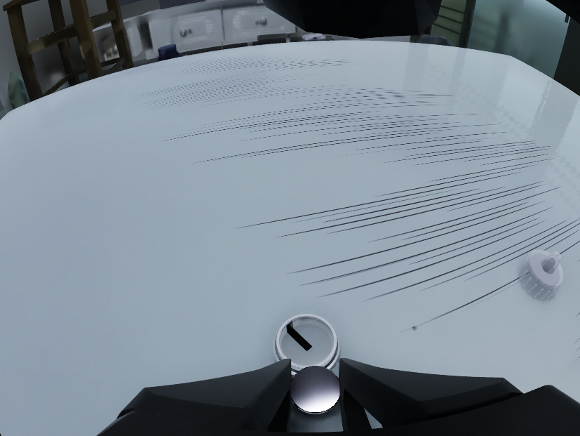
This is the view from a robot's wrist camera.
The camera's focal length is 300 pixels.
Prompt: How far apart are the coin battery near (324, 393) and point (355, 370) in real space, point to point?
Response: about 3.5 cm

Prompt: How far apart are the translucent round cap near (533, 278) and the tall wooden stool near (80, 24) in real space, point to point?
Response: about 144.4 cm

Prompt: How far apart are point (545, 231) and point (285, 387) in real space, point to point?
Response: about 20.9 cm

